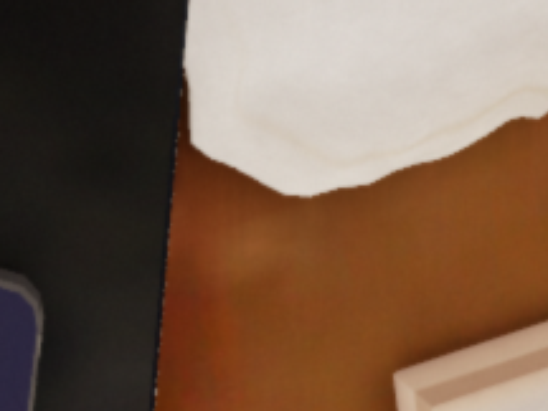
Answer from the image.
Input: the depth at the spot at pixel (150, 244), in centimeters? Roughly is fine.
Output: 28 cm
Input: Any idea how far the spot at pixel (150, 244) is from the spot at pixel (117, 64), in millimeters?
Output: 35 mm
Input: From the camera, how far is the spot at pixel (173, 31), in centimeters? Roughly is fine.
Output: 27 cm
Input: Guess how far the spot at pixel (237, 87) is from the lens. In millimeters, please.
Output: 334 mm
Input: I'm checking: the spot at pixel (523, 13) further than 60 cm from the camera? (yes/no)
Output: No
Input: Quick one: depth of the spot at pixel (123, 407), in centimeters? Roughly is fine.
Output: 29 cm
